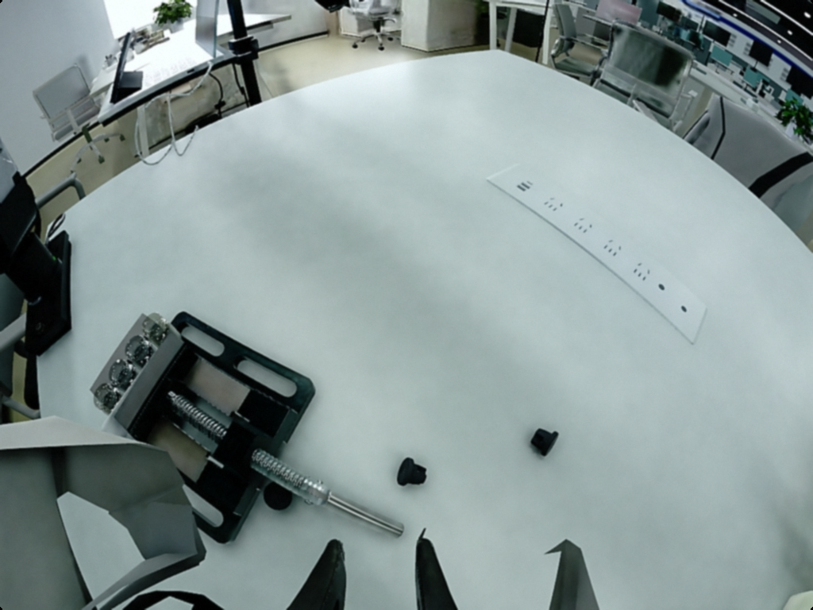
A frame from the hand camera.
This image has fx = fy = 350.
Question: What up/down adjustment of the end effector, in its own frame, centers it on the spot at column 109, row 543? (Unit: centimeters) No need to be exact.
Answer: down 12 centimetres

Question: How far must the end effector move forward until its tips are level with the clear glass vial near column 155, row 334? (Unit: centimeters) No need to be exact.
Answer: 12 centimetres

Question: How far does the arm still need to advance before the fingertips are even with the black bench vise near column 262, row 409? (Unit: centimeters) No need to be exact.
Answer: 11 centimetres

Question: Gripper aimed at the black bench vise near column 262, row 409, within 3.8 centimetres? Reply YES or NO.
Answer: NO

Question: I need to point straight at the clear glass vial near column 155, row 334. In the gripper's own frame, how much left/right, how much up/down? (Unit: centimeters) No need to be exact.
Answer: left 17 centimetres / up 2 centimetres

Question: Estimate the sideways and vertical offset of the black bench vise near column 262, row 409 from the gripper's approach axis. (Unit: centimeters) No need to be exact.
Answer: left 9 centimetres / down 3 centimetres

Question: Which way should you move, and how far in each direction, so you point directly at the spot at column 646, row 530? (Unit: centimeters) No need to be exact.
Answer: right 19 centimetres / down 11 centimetres

